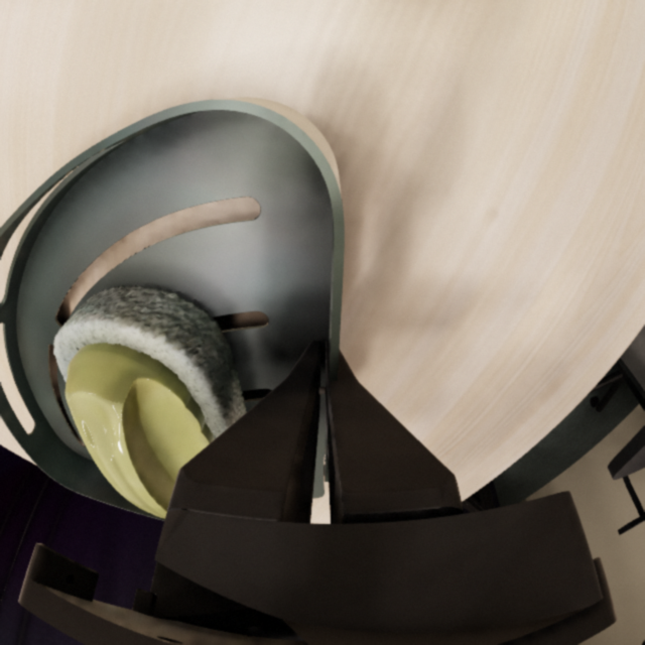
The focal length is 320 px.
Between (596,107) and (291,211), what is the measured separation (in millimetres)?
123

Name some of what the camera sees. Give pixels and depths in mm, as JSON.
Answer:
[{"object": "olive green sponge", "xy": [164, 412], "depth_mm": 99}]

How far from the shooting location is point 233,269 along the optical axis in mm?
102

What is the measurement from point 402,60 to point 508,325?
11.6 centimetres

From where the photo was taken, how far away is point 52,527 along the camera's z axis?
73.4 cm

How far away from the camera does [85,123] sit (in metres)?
0.078

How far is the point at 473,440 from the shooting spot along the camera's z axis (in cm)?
18.8

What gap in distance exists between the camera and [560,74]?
0.214ft

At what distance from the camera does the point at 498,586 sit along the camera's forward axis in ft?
0.098

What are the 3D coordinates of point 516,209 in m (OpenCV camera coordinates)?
(0.072, -0.042, 0.099)

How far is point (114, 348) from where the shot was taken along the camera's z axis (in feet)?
0.296

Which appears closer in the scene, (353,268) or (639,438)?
(353,268)

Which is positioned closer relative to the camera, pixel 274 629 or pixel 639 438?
pixel 274 629

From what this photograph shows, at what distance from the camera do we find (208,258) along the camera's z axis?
0.326 feet

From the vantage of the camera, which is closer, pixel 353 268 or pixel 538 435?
pixel 353 268

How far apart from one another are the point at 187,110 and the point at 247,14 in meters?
0.056

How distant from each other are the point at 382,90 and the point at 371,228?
47 mm

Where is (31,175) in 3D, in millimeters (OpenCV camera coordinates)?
(-123, -62, 86)
